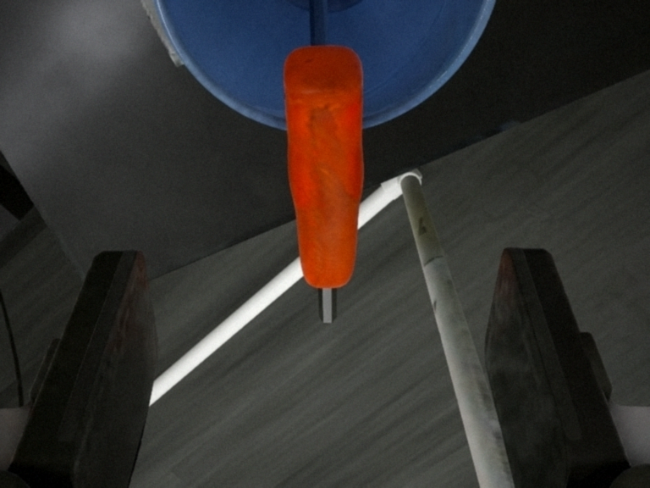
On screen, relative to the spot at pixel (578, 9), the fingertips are lower.
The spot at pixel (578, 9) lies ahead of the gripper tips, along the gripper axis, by 23.5 cm.
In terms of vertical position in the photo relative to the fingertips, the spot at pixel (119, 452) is further down.
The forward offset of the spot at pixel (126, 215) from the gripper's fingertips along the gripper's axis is 21.4 cm.
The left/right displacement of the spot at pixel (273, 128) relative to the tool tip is 2.3 cm to the left.
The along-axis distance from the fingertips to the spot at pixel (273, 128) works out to 22.4 cm.
